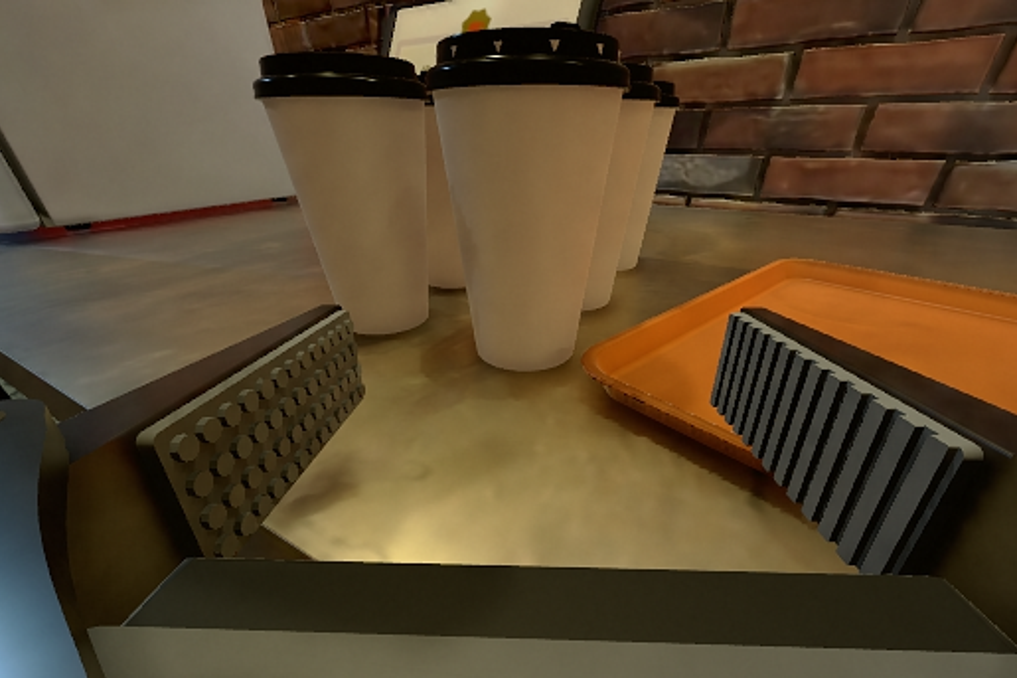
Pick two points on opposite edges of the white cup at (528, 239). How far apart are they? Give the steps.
Real size ≈ 12.7 cm
Endpoints: (528, 85), (528, 371)
Size in the image = 371 − 85 = 286 px
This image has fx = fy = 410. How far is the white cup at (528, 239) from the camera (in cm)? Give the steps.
Depth = focal length × real size ÷ size in the image = 410 × 12.7 ÷ 286 = 18.2 cm
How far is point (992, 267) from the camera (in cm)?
40.1
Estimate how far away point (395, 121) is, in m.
0.216
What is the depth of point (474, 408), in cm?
20.4
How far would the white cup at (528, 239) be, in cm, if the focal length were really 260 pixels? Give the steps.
Depth = focal length × real size ÷ size in the image = 260 × 12.7 ÷ 286 = 11.5 cm
